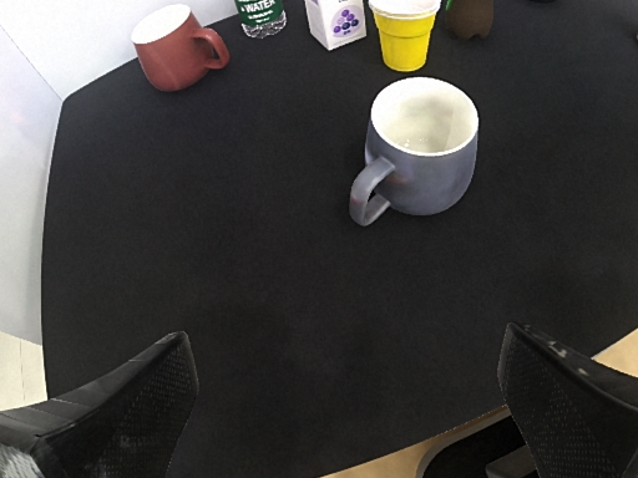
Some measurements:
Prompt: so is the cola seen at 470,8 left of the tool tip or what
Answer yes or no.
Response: no

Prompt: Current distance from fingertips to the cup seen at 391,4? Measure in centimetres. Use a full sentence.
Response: Distance from the claw tips to the cup seen at 391,4 is estimated at 40.8 cm.

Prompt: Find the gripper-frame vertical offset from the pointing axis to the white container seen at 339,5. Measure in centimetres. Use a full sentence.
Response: For the arm to point straight at the white container seen at 339,5, its up/down shift in gripper coordinates is 20.8 cm up.

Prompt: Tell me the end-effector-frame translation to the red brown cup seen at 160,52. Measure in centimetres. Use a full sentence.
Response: Relative to the gripper's fingertips, the red brown cup seen at 160,52 is positioned 21.0 cm to the left, 16.2 cm up and 33.1 cm forward.

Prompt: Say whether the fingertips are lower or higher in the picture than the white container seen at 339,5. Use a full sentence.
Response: The fingertips are lower in the picture.

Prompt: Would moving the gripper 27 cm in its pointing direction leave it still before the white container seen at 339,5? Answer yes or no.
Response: yes

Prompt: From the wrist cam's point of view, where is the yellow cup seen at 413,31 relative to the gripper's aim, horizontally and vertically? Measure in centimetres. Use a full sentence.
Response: The lateral and vertical move bringing the gripper in line with the yellow cup seen at 413,31 is 7.0 cm to the right and 16.5 cm up.

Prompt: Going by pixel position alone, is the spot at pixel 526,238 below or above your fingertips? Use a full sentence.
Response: The spot at pixel 526,238 appears above the fingertips in the photo.

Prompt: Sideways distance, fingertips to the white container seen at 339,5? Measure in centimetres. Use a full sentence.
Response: The side-to-side move that centers the gripper on the white container seen at 339,5 is 0.5 cm to the left.

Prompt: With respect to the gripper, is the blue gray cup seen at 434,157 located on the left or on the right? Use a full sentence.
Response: Relative to the gripper, the blue gray cup seen at 434,157 is on the right.

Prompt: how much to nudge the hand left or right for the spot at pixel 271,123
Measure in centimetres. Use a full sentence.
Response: For the fingers to line up with the spot at pixel 271,123, the hand should shift 7.7 cm to the left.

